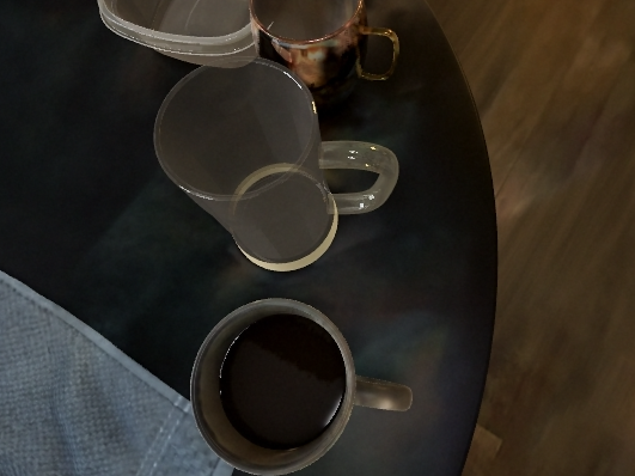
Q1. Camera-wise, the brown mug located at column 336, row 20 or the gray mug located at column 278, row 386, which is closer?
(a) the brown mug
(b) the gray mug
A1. b

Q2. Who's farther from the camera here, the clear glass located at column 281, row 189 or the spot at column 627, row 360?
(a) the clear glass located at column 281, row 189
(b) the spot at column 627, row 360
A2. b

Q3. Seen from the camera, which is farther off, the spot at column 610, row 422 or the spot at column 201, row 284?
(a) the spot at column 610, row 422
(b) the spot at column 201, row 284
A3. a

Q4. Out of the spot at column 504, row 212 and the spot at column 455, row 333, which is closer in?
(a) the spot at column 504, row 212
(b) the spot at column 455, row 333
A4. b

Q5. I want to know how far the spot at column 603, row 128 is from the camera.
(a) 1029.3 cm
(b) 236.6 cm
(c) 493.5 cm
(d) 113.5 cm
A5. d

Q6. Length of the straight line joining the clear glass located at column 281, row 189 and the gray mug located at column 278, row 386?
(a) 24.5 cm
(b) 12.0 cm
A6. b

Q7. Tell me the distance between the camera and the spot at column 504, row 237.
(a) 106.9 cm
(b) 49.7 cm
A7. a

